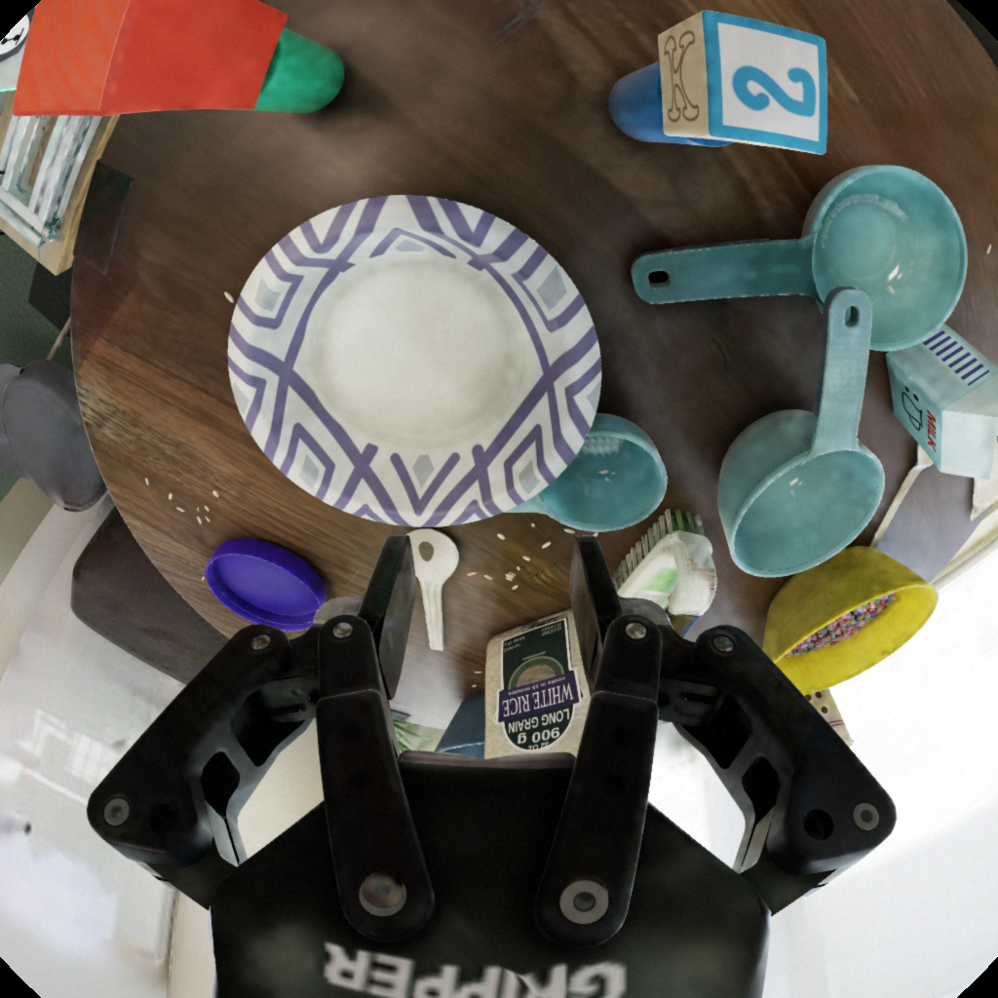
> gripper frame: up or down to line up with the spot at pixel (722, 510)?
Move the gripper down.
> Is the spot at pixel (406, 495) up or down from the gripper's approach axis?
It's down in the gripper's frame.
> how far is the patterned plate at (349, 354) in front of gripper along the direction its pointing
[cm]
Roughly 8.9cm ahead of the tips.
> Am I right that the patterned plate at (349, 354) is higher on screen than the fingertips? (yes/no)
Yes.
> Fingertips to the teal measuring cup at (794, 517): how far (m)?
The gap is 0.205m.
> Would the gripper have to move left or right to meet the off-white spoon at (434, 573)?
I'm going with left.
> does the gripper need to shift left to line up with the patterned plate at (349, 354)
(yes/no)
Yes
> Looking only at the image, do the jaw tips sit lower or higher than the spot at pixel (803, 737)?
The jaw tips are higher in the image.
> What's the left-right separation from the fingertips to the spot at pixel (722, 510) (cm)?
About 11.3cm to the right, I think.
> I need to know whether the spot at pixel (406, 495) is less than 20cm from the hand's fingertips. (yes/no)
Yes
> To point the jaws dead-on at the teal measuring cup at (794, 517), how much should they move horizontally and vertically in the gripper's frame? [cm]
Go 17.9cm to the right and 3.8cm down.
